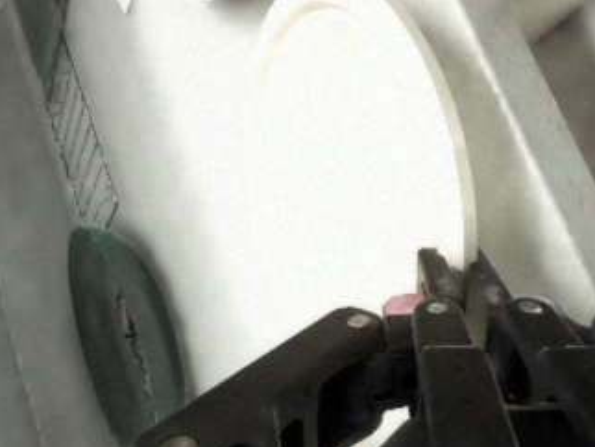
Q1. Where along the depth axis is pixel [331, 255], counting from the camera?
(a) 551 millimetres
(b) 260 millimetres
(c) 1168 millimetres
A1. b

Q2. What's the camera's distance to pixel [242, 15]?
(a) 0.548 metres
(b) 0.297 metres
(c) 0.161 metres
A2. b

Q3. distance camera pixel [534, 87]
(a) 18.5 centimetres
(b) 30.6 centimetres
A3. a

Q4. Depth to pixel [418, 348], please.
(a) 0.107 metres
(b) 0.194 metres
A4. a

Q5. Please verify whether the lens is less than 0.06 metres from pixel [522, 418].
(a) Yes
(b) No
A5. b

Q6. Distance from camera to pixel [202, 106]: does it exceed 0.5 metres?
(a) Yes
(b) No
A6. b

